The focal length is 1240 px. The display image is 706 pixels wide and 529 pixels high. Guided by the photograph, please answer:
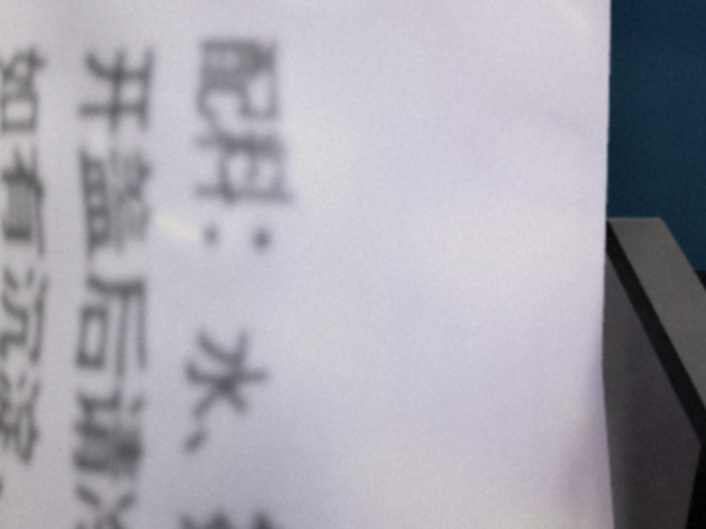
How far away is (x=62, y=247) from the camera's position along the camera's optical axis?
0.087m

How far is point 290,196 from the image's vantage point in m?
0.083

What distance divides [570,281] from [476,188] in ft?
0.041

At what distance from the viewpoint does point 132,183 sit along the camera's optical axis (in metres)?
0.084

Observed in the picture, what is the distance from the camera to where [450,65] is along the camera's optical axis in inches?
3.37

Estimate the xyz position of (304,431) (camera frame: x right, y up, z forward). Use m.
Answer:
(-0.003, -0.011, 0.083)

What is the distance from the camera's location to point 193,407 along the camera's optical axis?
0.273 feet

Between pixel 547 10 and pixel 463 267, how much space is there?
0.021 m

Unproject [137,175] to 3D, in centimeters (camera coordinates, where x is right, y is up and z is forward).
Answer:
(-1.5, 0.6, 8.4)

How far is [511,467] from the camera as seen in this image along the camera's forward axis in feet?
0.290

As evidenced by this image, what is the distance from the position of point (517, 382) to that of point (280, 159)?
2.4 centimetres

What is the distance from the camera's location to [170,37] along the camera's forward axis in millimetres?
83

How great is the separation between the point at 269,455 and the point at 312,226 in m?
0.016

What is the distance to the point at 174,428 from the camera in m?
0.083

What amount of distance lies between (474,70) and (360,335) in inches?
0.80

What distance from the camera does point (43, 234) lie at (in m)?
0.088

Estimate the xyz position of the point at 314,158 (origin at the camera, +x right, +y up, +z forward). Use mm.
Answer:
(-3, 7, 83)

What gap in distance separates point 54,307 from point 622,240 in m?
0.051
